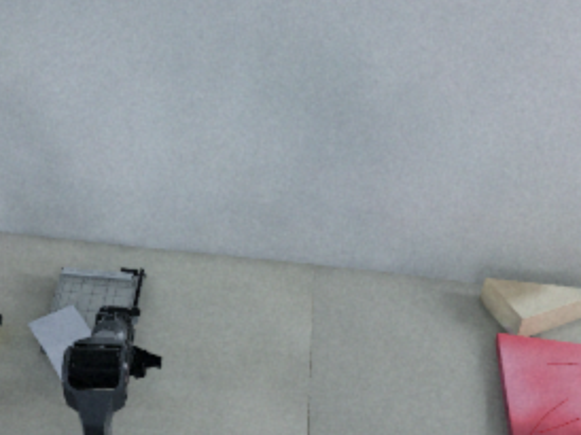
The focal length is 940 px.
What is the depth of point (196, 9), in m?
1.889
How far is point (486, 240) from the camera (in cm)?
214.6
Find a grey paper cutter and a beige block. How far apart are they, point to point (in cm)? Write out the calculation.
Grey paper cutter: pixel (83, 296), depth: about 207.4 cm
Beige block: pixel (565, 306), depth: about 206.3 cm
Gap across the image: about 106.0 cm
Depth gap = 207.4 - 206.3 = 1.1 cm
Straight-line distance = sqrt(gap across the image^2 + depth gap^2) = sqrt(106.0^2 + 1.1^2) = 106.0 cm
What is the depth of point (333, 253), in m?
2.213
